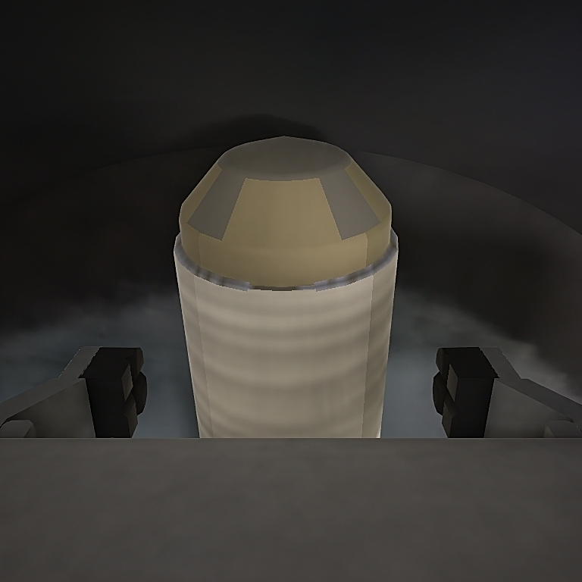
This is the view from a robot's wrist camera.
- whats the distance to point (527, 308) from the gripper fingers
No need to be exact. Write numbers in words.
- seven centimetres
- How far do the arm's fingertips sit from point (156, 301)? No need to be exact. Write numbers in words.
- four centimetres
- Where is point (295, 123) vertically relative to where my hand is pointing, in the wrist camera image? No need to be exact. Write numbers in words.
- six centimetres up
